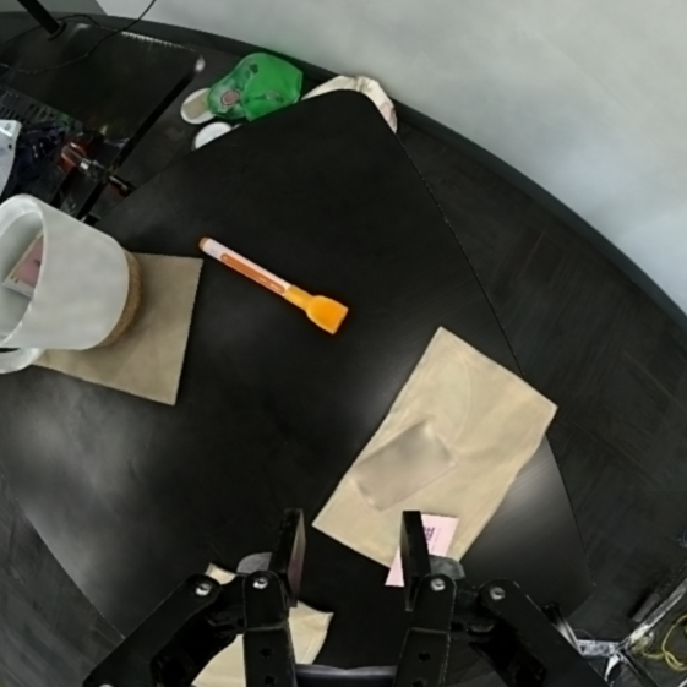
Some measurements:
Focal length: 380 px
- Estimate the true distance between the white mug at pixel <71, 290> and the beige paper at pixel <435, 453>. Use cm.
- 24.8 cm
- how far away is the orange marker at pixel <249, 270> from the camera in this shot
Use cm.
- 25.1 cm
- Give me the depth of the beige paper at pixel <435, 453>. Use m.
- 0.245 m
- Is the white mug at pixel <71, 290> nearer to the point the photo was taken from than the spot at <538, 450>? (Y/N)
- Y
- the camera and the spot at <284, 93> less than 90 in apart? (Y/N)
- Y
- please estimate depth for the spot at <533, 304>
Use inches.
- 47.3 in
